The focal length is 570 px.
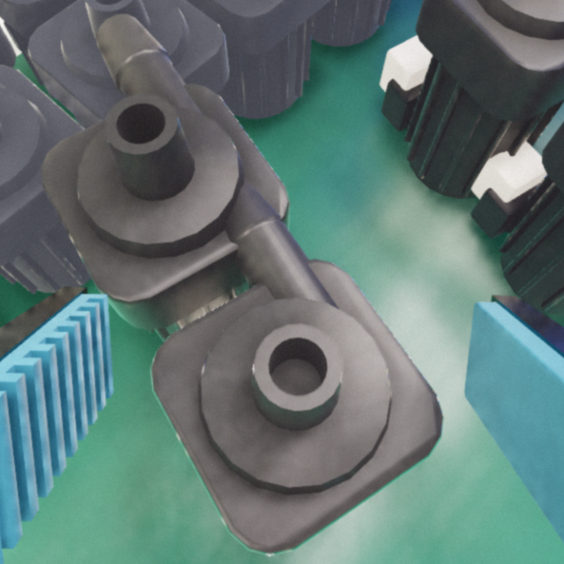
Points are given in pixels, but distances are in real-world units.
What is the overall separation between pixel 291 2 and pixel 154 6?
0.036m

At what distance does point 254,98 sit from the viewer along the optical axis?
185 millimetres

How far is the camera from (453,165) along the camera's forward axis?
165 mm

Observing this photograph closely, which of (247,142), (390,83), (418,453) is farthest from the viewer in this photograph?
(390,83)

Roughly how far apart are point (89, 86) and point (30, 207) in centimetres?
3.4

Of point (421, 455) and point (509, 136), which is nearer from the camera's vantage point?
point (421, 455)

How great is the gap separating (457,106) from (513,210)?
34 mm

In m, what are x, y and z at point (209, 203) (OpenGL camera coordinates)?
(-0.013, 0.014, -0.101)

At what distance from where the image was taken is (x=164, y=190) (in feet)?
0.323

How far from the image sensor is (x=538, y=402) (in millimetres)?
64

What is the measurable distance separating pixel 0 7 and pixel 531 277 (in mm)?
164

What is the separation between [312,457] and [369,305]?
28mm

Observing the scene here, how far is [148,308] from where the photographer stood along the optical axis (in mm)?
103

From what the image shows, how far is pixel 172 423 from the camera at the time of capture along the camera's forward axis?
0.092 m

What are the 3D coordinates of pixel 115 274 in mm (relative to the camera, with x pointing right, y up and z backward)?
(-30, 1, -101)

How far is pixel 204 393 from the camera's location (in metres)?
0.089

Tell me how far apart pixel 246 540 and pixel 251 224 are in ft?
0.170

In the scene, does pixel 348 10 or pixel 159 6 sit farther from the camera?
pixel 348 10

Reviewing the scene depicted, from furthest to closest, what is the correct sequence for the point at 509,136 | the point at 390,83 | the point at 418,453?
1. the point at 390,83
2. the point at 509,136
3. the point at 418,453

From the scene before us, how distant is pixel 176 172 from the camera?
0.097m

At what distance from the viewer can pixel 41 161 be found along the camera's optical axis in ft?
0.415

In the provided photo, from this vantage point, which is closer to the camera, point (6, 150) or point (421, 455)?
point (421, 455)

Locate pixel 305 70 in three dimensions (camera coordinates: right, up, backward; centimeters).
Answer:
(0.8, 7.2, -19.2)
